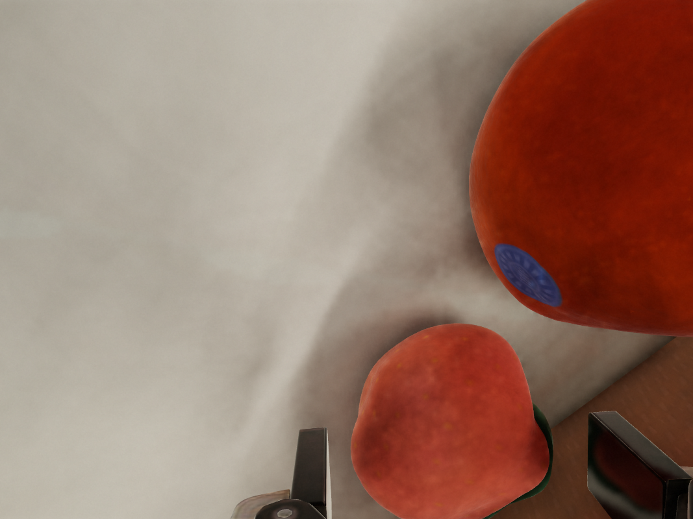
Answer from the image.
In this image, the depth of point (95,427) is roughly 6.7 in.
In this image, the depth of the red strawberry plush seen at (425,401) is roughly 6.0 in.
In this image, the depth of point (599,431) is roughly 6.0 in.
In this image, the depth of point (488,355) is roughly 6.3 in.
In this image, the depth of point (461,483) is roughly 6.1 in.
